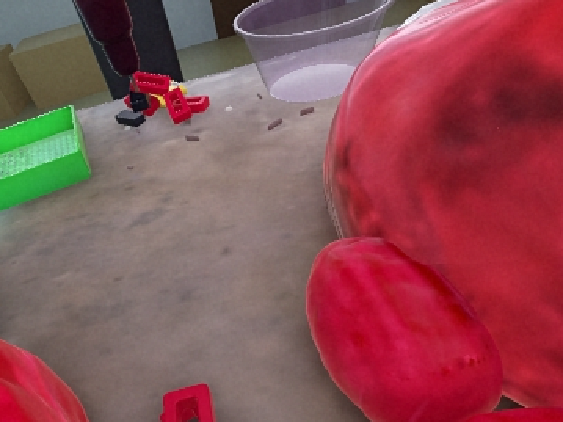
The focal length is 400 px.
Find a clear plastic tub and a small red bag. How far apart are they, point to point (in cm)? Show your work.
Clear plastic tub: pixel (284, 32), depth ≈ 48.9 cm
Small red bag: pixel (410, 323), depth ≈ 15.5 cm
Gap across the image ≈ 31.5 cm
Depth gap = 48.9 − 15.5 = 33.4 cm
Distance = √(gap across the image² + depth gap²) = √(31.5² + 33.4²) = 45.9 cm
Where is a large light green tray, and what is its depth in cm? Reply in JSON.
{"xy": [21, 167], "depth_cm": 46.7}
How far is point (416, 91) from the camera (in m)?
0.188
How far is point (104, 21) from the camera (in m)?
0.300
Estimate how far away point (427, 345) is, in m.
0.151
